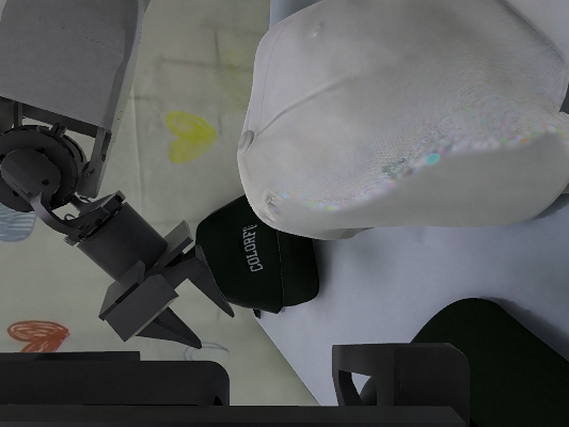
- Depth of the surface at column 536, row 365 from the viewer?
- Close to 225 mm.
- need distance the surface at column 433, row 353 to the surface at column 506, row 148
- approx 130 mm
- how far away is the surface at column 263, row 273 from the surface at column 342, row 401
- Approximately 372 mm.
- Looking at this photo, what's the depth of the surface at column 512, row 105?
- That's 186 mm.
